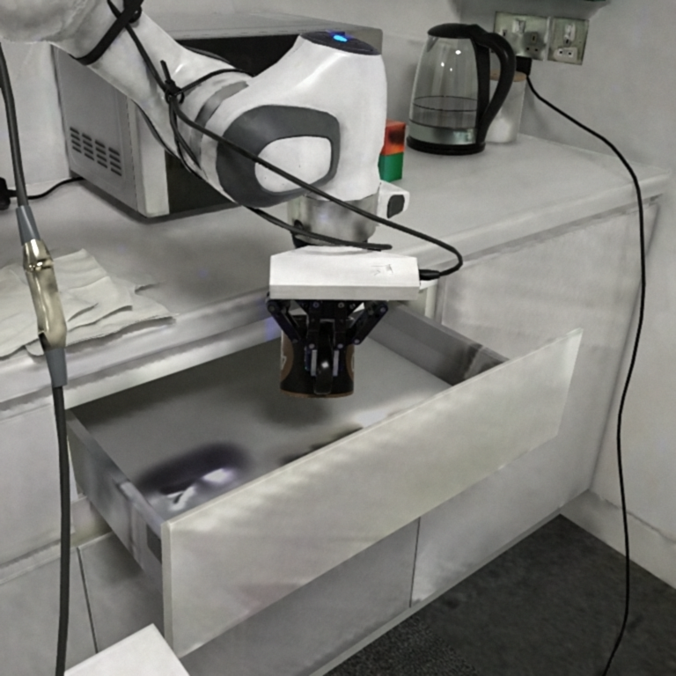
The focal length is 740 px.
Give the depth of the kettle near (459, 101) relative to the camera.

Approx. 1.442 m

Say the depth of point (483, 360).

Approx. 1.047 m

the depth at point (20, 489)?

Approx. 0.790 m

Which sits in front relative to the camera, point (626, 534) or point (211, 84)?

Point (211, 84)

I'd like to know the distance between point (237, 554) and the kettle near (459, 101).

Approx. 1.056 m

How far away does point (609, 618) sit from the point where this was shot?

Approx. 1.594 m

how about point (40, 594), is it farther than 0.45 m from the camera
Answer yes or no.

Yes

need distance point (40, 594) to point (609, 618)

Approx. 1.226 m

